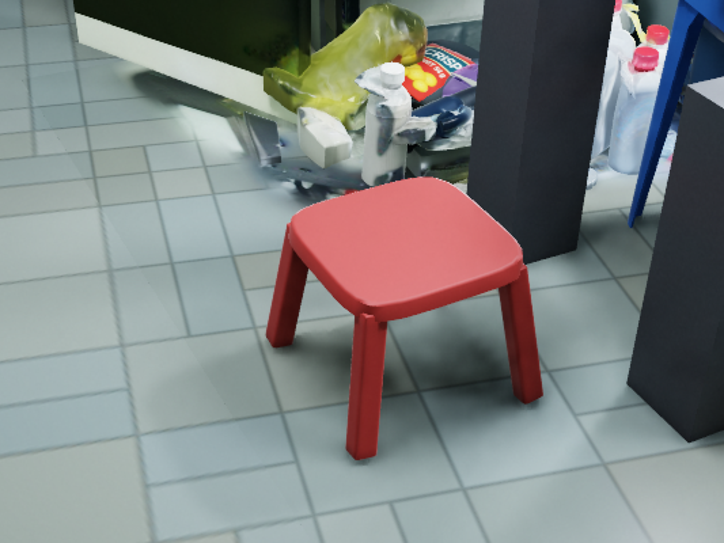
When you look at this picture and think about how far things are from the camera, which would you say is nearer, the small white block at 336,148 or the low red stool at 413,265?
low red stool
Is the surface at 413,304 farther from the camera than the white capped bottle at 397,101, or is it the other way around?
white capped bottle at 397,101
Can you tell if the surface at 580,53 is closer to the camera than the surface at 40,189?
yes
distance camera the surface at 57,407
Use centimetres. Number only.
168
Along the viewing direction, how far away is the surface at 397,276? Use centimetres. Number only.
155
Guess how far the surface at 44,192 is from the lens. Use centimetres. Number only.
214
